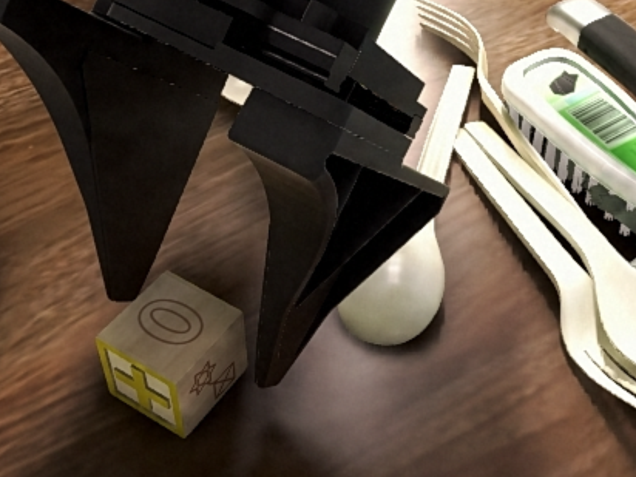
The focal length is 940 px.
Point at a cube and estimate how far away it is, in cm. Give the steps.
Pixel: (178, 351)
Opposite edges: (126, 404), (219, 298)
Span in the image = √((219 − 126)² + (404 − 298)²) = 141 px
Actual span ≈ 4.3 cm
Depth = focal length × actual span ÷ span in the image = 940 × 4.3 ÷ 141 = 28.7 cm
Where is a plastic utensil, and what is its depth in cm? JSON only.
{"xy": [575, 326], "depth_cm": 31.7}
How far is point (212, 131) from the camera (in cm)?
37.4
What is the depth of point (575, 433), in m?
0.293
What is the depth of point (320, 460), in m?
0.278
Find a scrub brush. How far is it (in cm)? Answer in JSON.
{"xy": [570, 101], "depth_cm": 36.7}
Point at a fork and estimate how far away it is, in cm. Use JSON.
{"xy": [508, 127], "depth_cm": 37.5}
